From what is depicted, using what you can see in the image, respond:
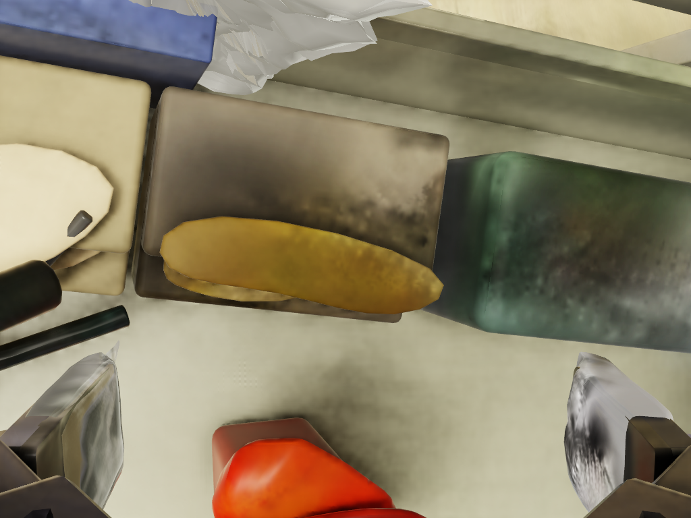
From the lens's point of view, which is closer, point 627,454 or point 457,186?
point 627,454

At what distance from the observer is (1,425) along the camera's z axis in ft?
1.32

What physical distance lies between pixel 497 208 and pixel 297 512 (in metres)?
0.16

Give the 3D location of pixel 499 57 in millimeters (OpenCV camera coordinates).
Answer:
(61, -80, 313)

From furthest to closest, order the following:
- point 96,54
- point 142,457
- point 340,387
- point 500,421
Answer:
point 500,421, point 340,387, point 142,457, point 96,54

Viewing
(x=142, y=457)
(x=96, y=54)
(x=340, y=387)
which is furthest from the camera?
(x=340, y=387)

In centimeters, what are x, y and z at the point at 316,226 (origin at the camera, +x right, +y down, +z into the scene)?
(-1.2, -1.3, 32.4)

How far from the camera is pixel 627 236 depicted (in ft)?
1.22

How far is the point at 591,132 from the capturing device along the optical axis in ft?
1.51

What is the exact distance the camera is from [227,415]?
43.6 cm

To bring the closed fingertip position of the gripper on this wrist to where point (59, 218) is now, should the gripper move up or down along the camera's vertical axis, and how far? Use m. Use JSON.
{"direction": "up", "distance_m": 0.042}

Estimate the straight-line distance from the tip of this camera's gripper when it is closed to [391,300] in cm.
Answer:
15.7

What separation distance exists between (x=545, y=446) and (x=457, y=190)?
0.20 m

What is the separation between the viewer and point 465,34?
29.0 centimetres

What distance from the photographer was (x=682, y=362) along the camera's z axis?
0.52 meters

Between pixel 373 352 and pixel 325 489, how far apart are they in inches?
5.76

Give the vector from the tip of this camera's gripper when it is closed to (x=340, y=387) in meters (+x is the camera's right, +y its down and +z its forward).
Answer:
(-0.003, 0.047, 0.283)

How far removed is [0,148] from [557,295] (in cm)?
24.2

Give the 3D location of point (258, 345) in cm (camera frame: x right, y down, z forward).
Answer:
(-4.8, 4.8, 43.9)

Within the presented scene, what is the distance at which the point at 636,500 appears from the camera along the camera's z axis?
8.1cm

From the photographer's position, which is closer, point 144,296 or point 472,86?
point 144,296

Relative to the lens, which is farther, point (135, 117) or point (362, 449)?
point (362, 449)

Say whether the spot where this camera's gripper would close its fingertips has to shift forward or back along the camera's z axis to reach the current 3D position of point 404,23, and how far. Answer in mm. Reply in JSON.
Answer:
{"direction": "forward", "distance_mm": 114}

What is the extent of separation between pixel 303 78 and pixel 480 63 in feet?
0.38

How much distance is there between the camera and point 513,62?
31.8 centimetres

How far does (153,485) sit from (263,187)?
7.91 inches

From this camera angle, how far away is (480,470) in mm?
482
